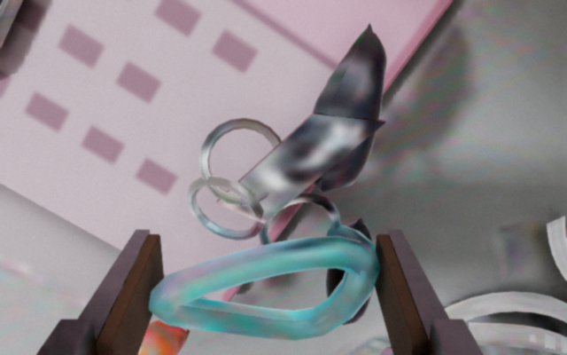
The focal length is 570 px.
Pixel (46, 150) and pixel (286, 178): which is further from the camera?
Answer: pixel (46, 150)
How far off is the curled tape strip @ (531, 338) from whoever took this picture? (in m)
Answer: 0.214
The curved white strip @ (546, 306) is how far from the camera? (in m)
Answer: 0.220
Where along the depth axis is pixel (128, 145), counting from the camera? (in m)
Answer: 0.196
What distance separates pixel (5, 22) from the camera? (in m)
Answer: 0.172
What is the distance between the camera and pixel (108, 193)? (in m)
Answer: 0.202
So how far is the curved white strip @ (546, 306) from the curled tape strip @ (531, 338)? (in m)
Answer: 0.015
